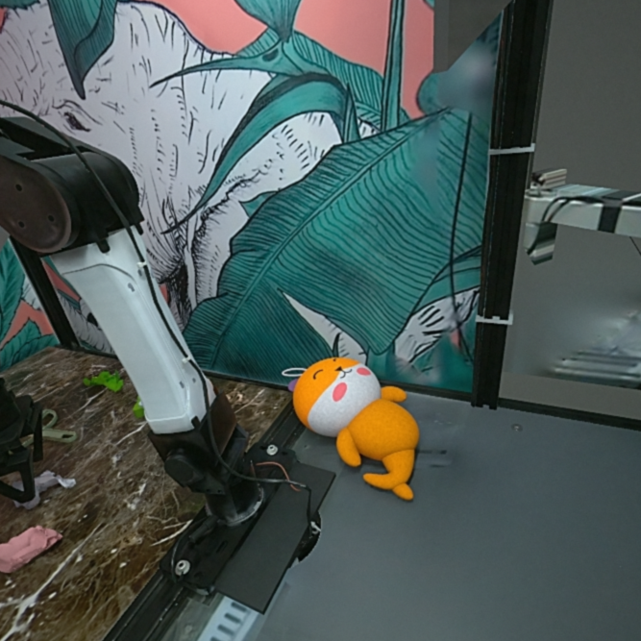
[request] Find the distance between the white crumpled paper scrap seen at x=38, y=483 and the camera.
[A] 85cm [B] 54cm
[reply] [B]
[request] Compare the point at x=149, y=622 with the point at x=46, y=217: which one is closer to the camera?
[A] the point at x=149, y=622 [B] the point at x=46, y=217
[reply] [B]
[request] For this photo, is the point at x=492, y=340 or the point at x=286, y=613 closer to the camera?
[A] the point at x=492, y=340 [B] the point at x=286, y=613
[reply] [B]
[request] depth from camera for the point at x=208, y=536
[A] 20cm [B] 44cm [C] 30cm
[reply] [B]
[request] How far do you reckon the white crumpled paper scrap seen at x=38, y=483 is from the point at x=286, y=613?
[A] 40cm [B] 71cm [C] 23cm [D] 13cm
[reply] [A]
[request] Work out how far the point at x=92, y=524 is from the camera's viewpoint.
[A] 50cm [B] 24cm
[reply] [A]
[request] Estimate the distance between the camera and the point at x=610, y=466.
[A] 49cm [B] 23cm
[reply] [A]
